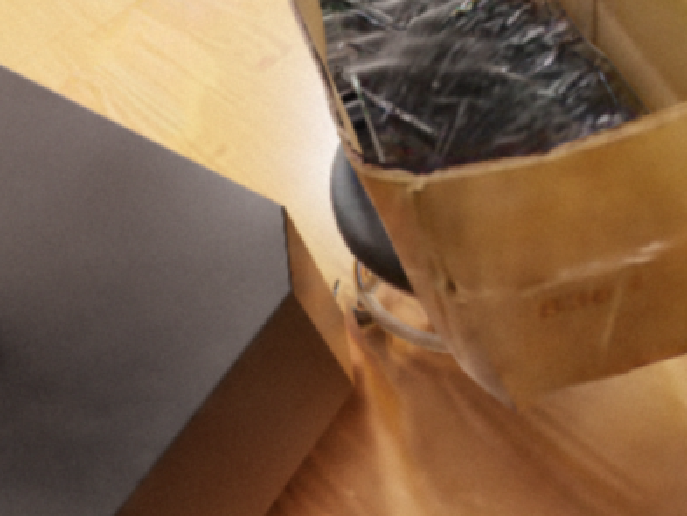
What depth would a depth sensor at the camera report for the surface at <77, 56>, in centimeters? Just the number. 120
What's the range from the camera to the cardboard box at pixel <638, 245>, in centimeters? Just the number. 33
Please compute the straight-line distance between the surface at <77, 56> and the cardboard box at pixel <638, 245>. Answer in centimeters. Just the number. 117
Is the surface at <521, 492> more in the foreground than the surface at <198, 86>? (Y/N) Y
